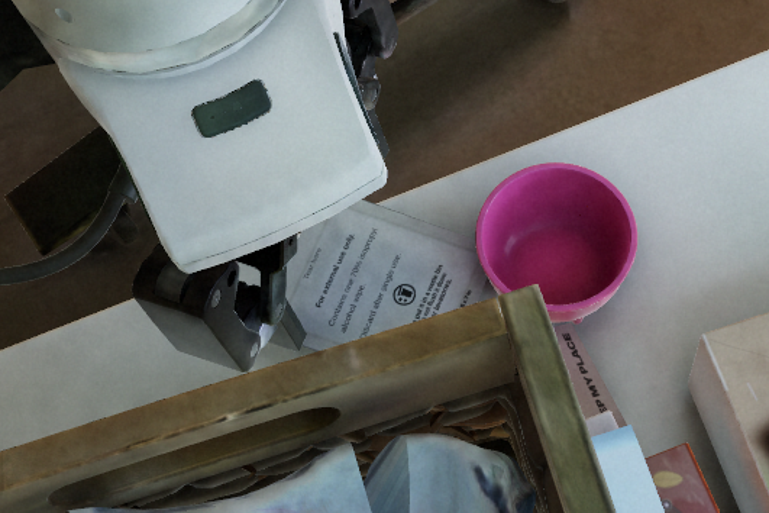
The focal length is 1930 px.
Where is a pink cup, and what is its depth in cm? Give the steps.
Position in the image: (562, 241)
Edges: (485, 200), (626, 274)
Size in pixels = √((626 - 485)² + (274 - 200)²) = 159 px
Actual size ≈ 5.9 cm
Distance = focal length · actual size / size in pixels = 1930 · 5.9 / 159 = 71.6 cm
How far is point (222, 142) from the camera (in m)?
0.51
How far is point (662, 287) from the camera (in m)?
0.74
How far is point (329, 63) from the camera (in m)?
0.52
